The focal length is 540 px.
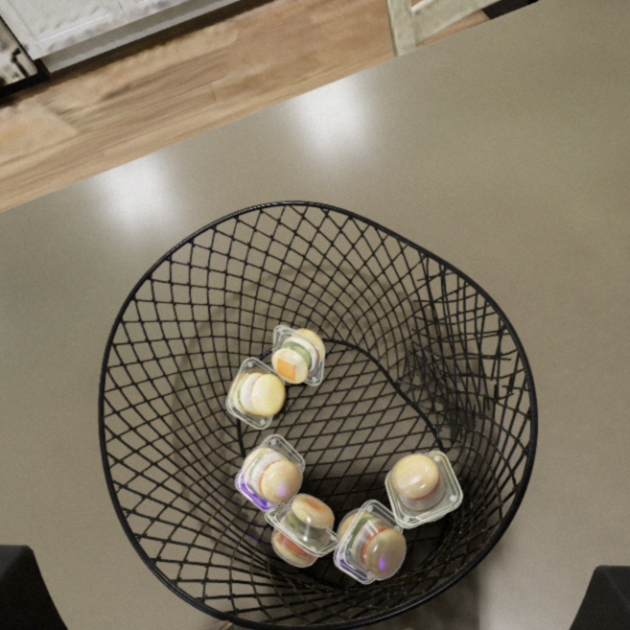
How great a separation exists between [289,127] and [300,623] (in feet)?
1.222

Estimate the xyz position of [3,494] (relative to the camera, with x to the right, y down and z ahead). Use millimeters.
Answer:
(-201, 116, 350)

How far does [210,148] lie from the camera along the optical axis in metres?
0.474

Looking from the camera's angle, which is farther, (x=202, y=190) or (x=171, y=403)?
(x=202, y=190)

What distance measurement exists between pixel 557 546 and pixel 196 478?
201 millimetres

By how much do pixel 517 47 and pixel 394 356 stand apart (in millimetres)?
307

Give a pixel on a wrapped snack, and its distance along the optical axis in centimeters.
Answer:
(292, 354), 31.8 centimeters

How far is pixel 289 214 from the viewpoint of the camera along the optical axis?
41.8 centimetres

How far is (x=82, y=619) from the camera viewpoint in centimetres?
30.3

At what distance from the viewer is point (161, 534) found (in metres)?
0.317

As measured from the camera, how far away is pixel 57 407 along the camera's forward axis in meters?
0.374

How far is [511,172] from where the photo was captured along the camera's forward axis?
1.293 feet

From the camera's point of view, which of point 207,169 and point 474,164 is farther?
point 207,169

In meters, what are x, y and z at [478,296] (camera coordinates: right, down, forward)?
(0.106, -0.012, 0.350)

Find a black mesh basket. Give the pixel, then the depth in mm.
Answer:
[225, 616], 191 mm

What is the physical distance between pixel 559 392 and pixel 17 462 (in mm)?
344

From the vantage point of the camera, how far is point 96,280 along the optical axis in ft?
1.392

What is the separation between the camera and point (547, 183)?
15.07 inches

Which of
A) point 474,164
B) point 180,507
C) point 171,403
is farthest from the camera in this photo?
point 474,164
